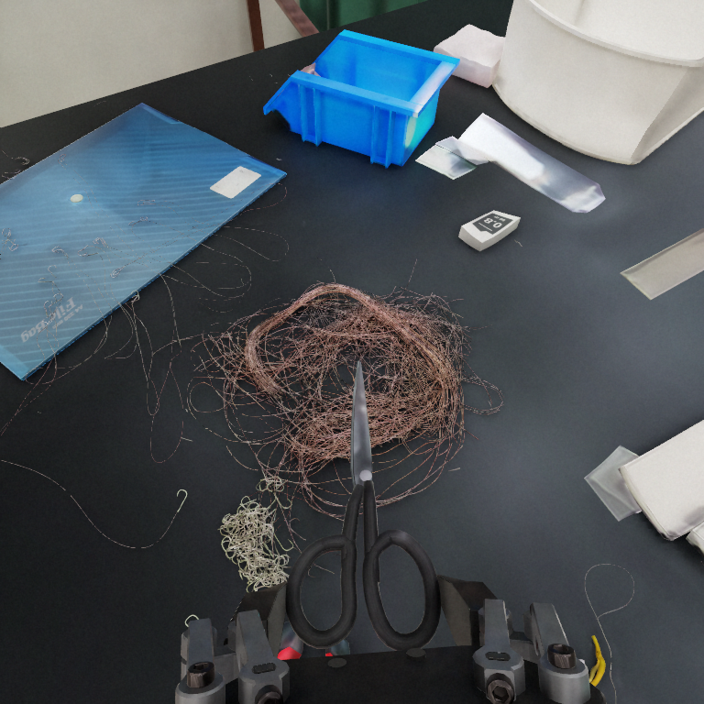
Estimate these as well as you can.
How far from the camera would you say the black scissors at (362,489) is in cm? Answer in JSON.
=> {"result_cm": 22.9}
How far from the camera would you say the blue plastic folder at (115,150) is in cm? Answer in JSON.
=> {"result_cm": 55.3}
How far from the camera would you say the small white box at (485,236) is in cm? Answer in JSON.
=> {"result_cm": 47.1}
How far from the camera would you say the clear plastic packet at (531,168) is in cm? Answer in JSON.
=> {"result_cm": 55.4}
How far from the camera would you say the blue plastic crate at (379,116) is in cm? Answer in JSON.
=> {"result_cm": 51.8}
